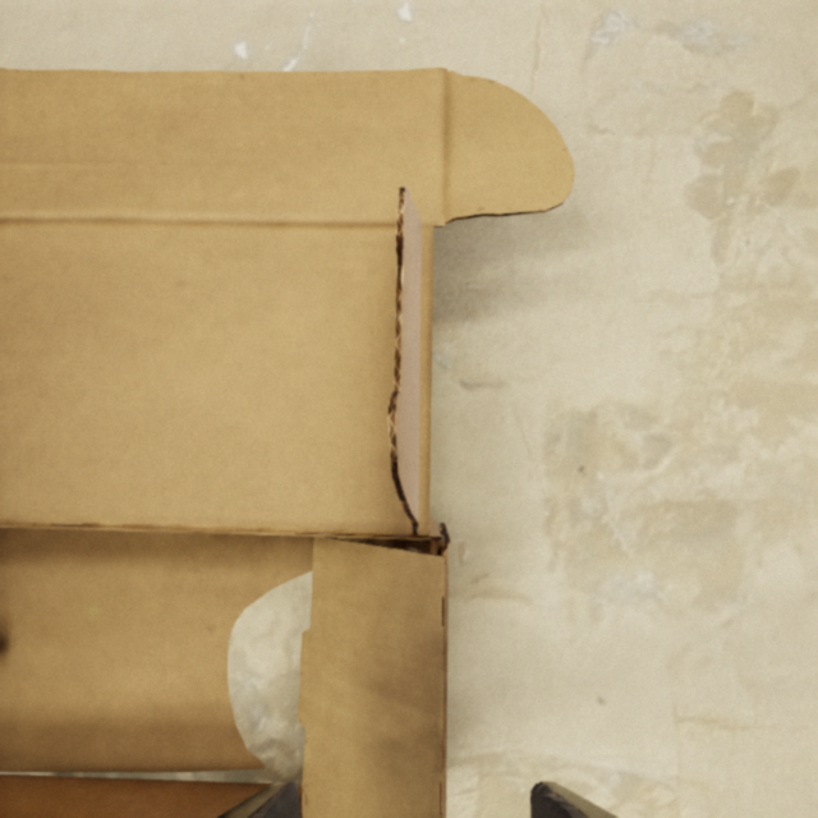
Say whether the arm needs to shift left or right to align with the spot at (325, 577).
Left.
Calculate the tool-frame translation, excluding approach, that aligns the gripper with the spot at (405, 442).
Left: 1 mm, then up: 69 mm.
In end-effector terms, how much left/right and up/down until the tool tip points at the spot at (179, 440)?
Left: 66 mm, then up: 57 mm.
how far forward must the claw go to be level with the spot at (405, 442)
Approximately 13 mm.
